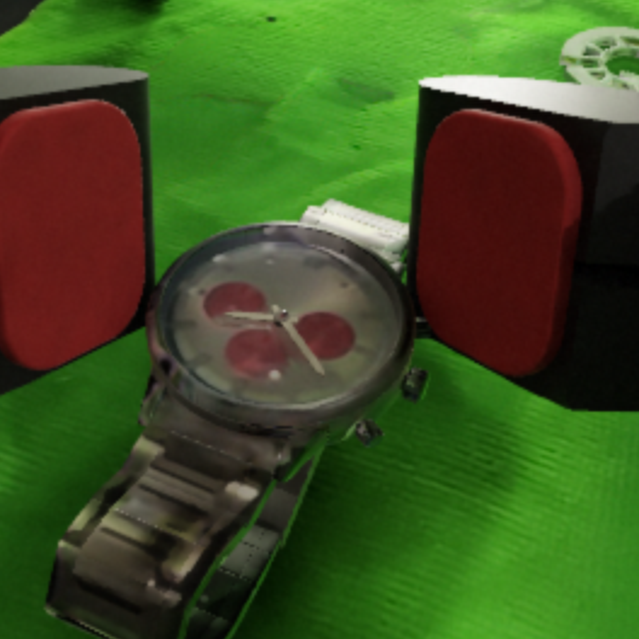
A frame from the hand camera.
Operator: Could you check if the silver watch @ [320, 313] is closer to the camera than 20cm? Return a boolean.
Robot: True
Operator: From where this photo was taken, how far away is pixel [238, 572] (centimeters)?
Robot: Roughly 14.7cm.
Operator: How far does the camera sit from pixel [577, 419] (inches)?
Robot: Maybe 7.3in.
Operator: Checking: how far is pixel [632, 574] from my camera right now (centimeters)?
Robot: It's 16.4cm away.
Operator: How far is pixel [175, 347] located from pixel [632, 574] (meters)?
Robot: approx 0.088m
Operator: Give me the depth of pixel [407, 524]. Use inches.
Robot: Pixel [407, 524] sits about 6.6in away.
